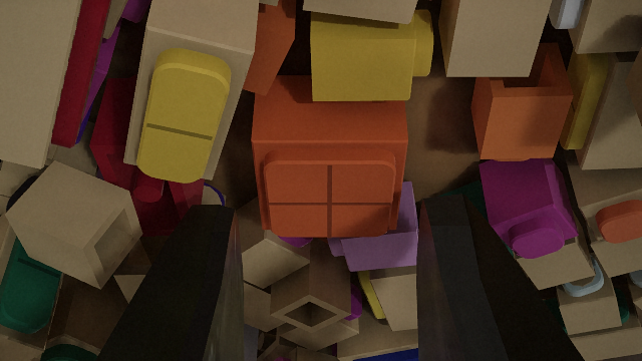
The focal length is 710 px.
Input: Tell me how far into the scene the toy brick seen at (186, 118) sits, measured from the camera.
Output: 5.4 cm
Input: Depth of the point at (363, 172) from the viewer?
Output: 7.2 cm
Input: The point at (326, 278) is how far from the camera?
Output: 9.6 cm
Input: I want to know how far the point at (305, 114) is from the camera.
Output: 7.4 cm
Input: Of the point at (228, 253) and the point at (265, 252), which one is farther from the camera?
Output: the point at (265, 252)
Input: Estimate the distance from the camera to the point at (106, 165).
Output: 7.2 cm
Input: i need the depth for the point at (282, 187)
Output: 7.4 cm
